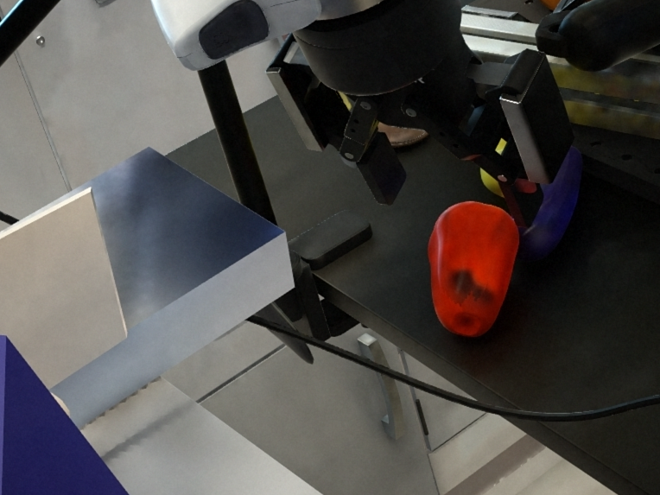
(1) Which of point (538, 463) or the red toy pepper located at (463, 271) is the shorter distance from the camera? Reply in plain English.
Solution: The red toy pepper located at (463, 271) is the nearer one.
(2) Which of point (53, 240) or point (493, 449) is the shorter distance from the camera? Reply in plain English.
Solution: Point (53, 240) is the nearer one.
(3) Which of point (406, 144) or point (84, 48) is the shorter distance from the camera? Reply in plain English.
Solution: Point (406, 144) is the nearer one.
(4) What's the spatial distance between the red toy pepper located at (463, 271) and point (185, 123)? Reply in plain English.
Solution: Looks like 1.9 feet.
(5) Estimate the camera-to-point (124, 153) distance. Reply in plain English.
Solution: Maybe 4.4 feet.
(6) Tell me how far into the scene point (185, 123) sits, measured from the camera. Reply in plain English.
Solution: 4.5 feet, roughly.
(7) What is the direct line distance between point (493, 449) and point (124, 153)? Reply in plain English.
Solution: Just about 2.0 feet.
